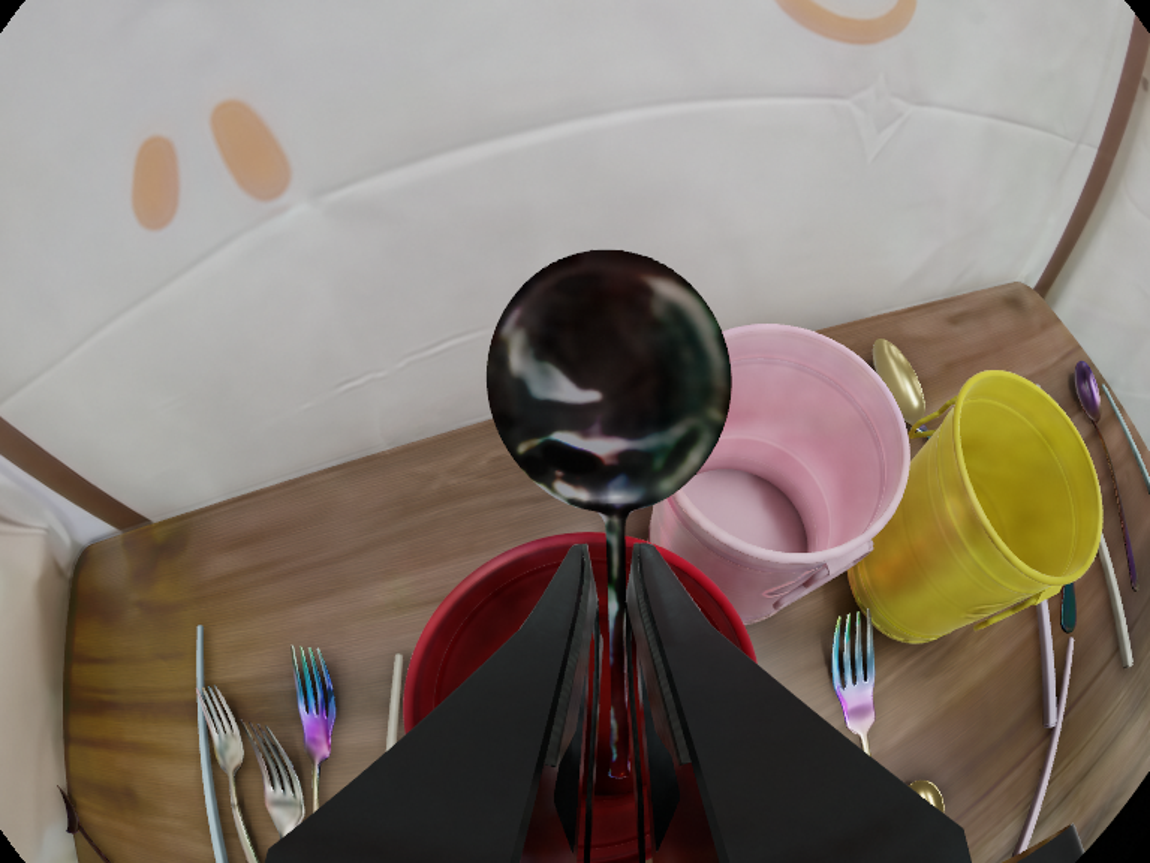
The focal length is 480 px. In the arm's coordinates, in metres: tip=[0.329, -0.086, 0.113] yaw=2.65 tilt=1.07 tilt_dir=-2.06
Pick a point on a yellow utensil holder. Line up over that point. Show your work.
Yellow utensil holder: at (984, 483)
Going straight down, the gripper lands at: (610, 645)
Gap right in the picture ~ 0.203 m
Gap up in the picture ~ 0.049 m
Picture right, in the arm's axes = (cos(yaw), sin(yaw)) = (cos(2.65), sin(2.65)) = (-0.882, 0.472)
Picture up, in the arm's axes = (-sin(yaw), cos(yaw)) = (-0.472, -0.882)
Move = gap right * picture right + gap up * picture up = 0.203 * (-0.882, 0.472) + 0.049 * (-0.472, -0.882) = (-0.202, 0.053) m
Target = tip + move = (0.329, -0.086) + (-0.202, 0.053) = (0.127, -0.033) m
Distance to move = sqrt((-0.202)**2 + 0.053**2) = 0.209 m
Lined up already (within 0.02 m)? 0.209 >= 0.02, so no
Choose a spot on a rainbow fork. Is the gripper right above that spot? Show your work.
Rainbow fork: at (316, 725)
Going straight down, the gripper lands at: (610, 645)
Gap right in the picture ~ -0.150 m
Gap up in the picture ~ -0.052 m
Picture right, in the arm's axes = (cos(yaw), sin(yaw)) = (cos(2.65), sin(2.65)) = (-0.882, 0.472)
Picture up, in the arm's axes = (-sin(yaw), cos(yaw)) = (-0.472, -0.882)
Move = gap right * picture right + gap up * picture up = -0.150 * (-0.882, 0.472) + (-0.052) * (-0.472, -0.882) = (0.157, -0.025) m
Target = tip + move = (0.329, -0.086) + (0.157, -0.025) = (0.486, -0.111) m
Distance to move = sqrt(0.157**2 + (-0.025)**2) = 0.159 m
Lined up (within 0.02 m)? 0.159 >= 0.02, so no
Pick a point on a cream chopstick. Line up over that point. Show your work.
Cream chopstick: at (1101, 550)
Going straight down, the gripper lands at: (610, 645)
Gap right in the picture ~ 0.359 m
Gap up in the picture ~ -0.002 m
Picture right, in the arm's axes = (cos(yaw), sin(yaw)) = (cos(2.65), sin(2.65)) = (-0.882, 0.472)
Picture up, in the arm's axes = (-sin(yaw), cos(yaw)) = (-0.472, -0.882)
Move = gap right * picture right + gap up * picture up = 0.359 * (-0.882, 0.472) + (-0.002) * (-0.472, -0.882) = (-0.316, 0.171) m
Target = tip + move = (0.329, -0.086) + (-0.316, 0.171) = (0.013, 0.085) m
Distance to move = sqrt((-0.316)**2 + 0.171**2) = 0.359 m
Lined up already (within 0.02 m)? 0.359 >= 0.02, so no
